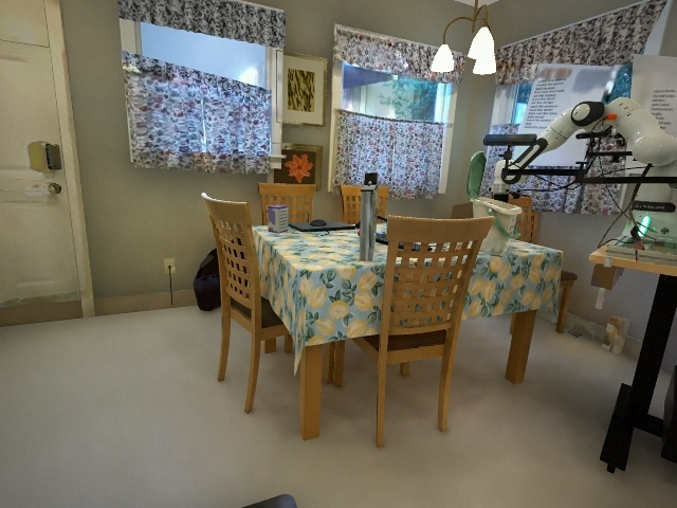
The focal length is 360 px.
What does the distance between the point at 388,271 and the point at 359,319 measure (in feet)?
0.749

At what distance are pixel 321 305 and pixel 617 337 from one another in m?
2.155

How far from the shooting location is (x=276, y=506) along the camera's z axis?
1.180 metres

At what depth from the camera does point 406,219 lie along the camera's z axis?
1185mm

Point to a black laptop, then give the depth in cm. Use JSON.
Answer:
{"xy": [300, 225], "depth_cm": 199.8}

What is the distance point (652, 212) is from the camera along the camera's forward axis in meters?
1.381

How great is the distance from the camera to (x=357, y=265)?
4.362ft

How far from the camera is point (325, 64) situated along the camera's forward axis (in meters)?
2.756

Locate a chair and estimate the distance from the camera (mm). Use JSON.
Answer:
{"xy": [255, 307], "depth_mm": 1507}

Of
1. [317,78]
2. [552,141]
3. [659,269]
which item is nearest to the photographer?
[659,269]

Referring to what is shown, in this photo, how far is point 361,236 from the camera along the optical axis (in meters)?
1.360

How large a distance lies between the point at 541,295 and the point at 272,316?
1296 mm

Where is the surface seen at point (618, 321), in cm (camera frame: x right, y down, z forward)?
(179.3, 43.0, 230.6)

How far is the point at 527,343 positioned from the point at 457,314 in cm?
72.1

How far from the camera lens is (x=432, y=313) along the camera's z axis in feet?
4.646

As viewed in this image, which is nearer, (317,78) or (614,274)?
(614,274)

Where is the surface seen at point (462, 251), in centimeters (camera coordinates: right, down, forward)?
(46.3, -1.0, 134.0)

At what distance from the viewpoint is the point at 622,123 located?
1457mm

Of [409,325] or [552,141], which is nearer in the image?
[409,325]
